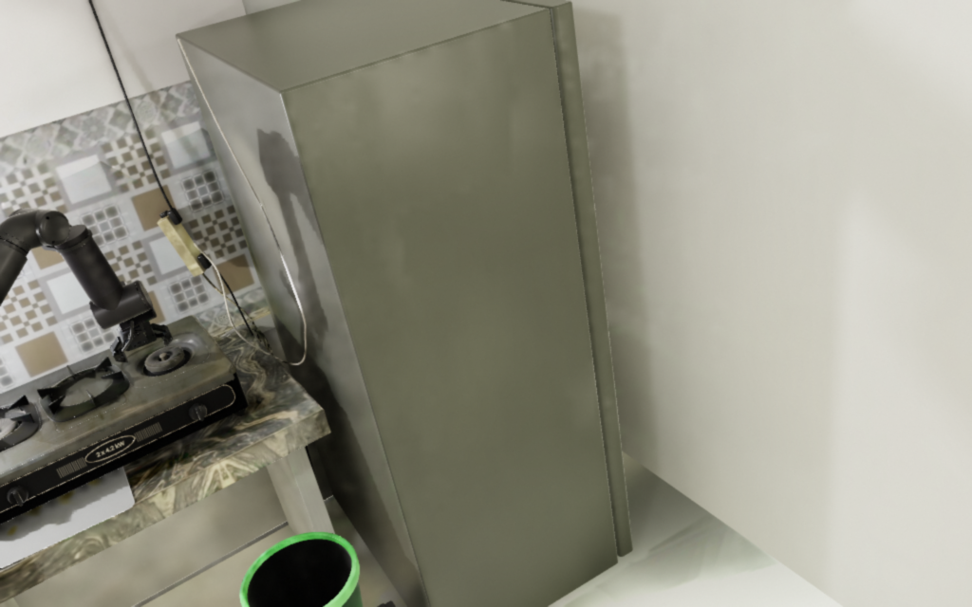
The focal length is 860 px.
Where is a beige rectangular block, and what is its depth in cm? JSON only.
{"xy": [185, 251], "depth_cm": 257.3}
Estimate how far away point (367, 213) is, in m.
1.856
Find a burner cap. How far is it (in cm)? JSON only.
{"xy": [163, 366], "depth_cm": 235.6}
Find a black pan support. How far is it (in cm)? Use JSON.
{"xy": [71, 411], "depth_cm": 221.6}
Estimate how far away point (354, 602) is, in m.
2.241
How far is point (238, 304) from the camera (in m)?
2.809
